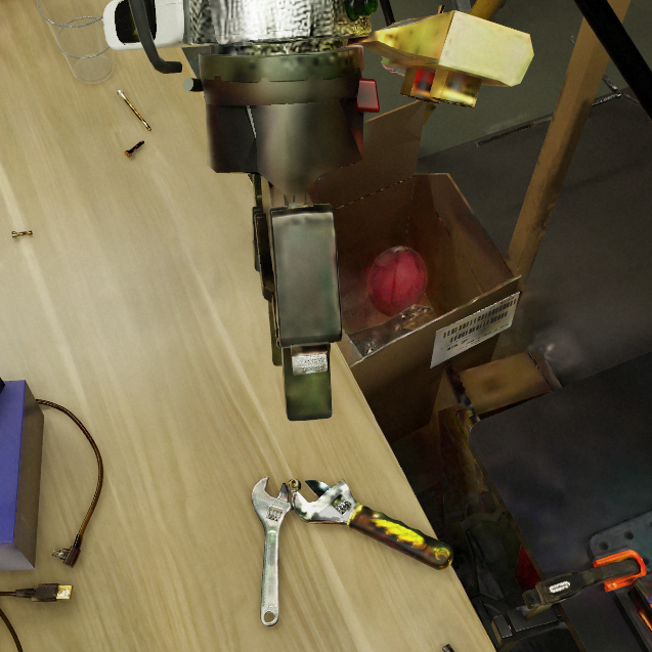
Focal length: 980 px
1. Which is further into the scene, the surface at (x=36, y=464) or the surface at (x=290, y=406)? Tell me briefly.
The surface at (x=36, y=464) is the farther one.
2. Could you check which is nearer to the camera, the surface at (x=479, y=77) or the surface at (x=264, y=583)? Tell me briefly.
The surface at (x=479, y=77), I think.
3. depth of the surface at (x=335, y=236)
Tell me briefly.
Maybe 41.4 cm.
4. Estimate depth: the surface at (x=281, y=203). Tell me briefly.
Looks like 44.0 cm.
